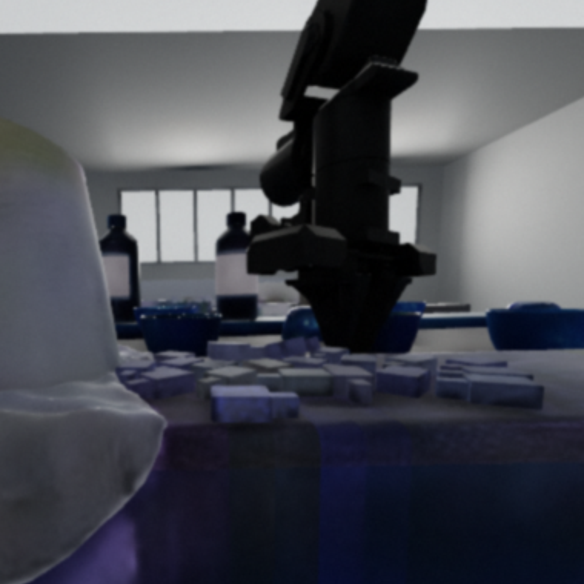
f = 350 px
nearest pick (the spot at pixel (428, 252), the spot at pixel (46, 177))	The spot at pixel (46, 177).
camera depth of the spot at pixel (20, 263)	11.2 centimetres.
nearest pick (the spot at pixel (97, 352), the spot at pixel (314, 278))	The spot at pixel (97, 352).
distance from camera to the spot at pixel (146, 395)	13.9 centimetres.
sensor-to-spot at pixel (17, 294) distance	11.0 centimetres.
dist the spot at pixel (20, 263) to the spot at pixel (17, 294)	1.2 centimetres.
